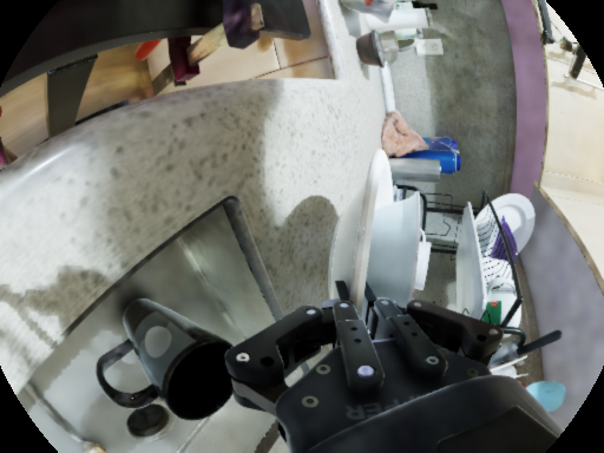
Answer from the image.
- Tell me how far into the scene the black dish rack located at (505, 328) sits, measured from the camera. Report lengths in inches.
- 10.4 in
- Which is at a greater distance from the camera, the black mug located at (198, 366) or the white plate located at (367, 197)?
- the black mug
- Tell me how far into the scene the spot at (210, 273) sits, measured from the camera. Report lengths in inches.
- 12.3 in
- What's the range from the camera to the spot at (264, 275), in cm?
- 23.3 cm
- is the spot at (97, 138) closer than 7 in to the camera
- yes
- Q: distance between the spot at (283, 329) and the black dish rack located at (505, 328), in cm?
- 42.7 cm
